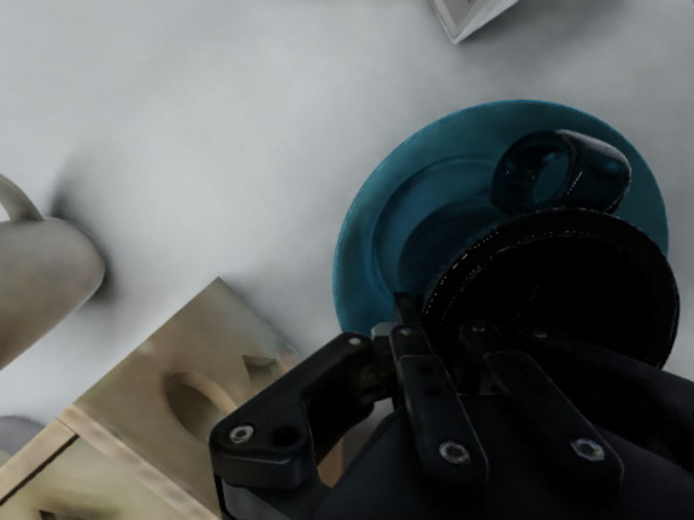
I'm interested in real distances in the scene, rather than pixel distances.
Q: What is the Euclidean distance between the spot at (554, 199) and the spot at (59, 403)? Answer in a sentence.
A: Measured point to point, the spot at (554, 199) and the spot at (59, 403) are 377 mm apart.
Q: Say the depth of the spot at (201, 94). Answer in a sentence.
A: Looking through the camera, the spot at (201, 94) is about 229 mm away.
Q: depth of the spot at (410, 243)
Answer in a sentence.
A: The z-distance from the camera to the spot at (410, 243) is 201 mm.
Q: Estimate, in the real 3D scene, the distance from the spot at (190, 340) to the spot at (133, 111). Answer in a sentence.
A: The spot at (190, 340) and the spot at (133, 111) are 155 mm apart.
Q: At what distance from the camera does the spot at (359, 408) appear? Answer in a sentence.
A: Measured from the camera, the spot at (359, 408) is 120 mm away.
